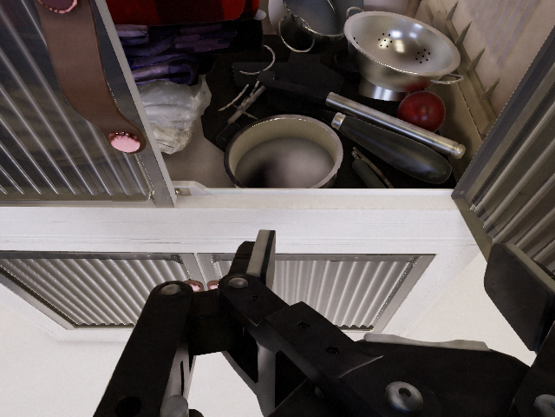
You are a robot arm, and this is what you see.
[request] is the dark-handled utensil at x=391, y=151 more distant from the lens than the turner at x=301, y=66
Format: JSON
[reply] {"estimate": false}
[request] What's the distance to the small colander at x=420, y=54 from the camera position, in centimeters? Format: JSON
[reply] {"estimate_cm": 35.4}
[request] How far away does point x=206, y=402 sit from the point where this was shot, in centimeters? Format: JSON
[reply] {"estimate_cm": 46.7}
[request] Quick one: how much further out is point x=230, y=74 than point x=270, y=306, in centimeters? Format: JSON
[reply] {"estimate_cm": 29.2}
[request] distance from the small colander at x=420, y=54 to point x=64, y=338, in centimeters? Format: JSON
[reply] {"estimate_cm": 54.3}
